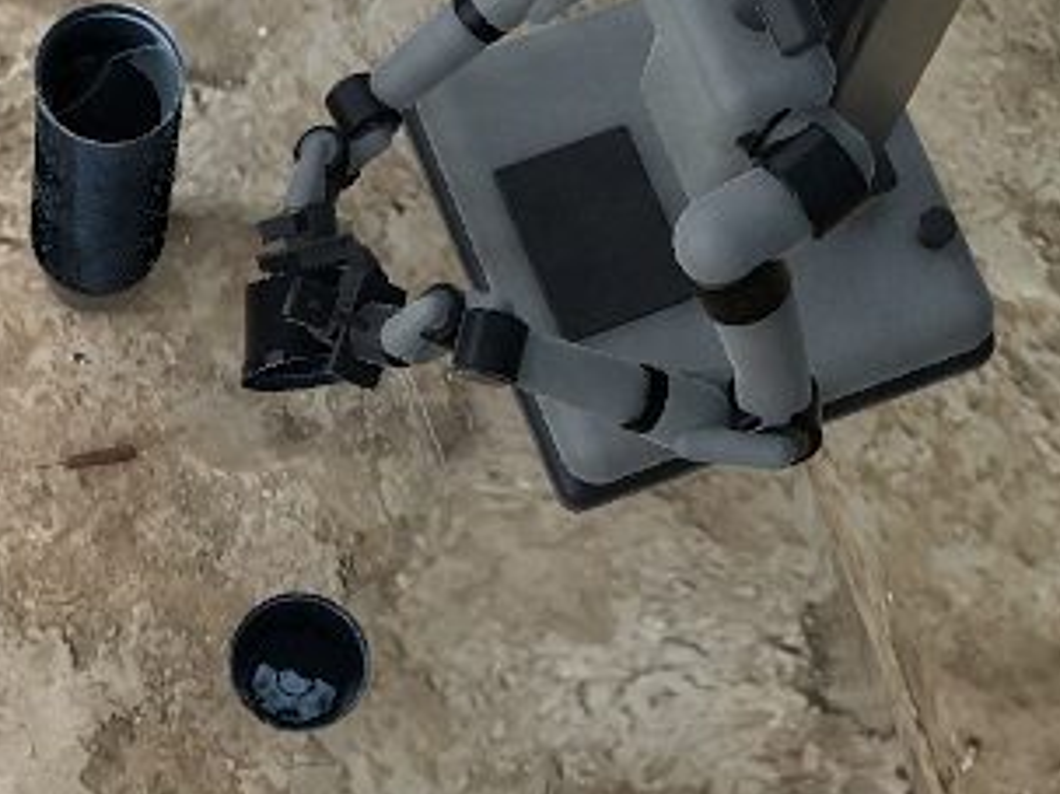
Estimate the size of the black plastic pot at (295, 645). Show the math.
Real span ~ 15.6 cm
Edges: (248, 713), (349, 612)
Span in pixels = sqrt((349 - 248)**2 + (713 - 612)**2) = 143 px
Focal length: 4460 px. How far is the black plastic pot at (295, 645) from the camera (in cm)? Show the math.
Depth = focal length * real span / span in pixels = 4460 * 15.6 / 143 = 486.5 cm
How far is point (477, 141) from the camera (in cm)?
463.1
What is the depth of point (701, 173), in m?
4.268
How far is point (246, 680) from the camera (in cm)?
466.6
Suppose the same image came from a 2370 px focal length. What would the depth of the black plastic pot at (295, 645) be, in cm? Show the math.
Depth = focal length * real span / span in pixels = 2370 * 15.6 / 143 = 258.5 cm
